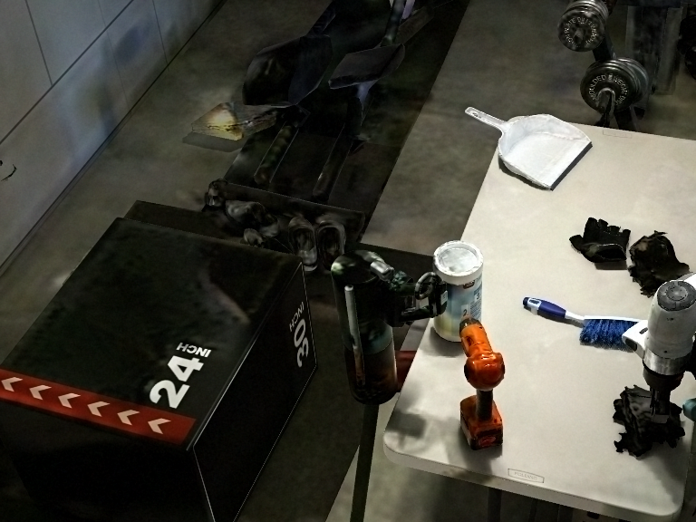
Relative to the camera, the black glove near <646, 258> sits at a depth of 2.53 meters.
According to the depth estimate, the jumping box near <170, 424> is 2.77 meters from the camera.
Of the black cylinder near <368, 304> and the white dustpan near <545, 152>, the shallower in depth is the black cylinder.
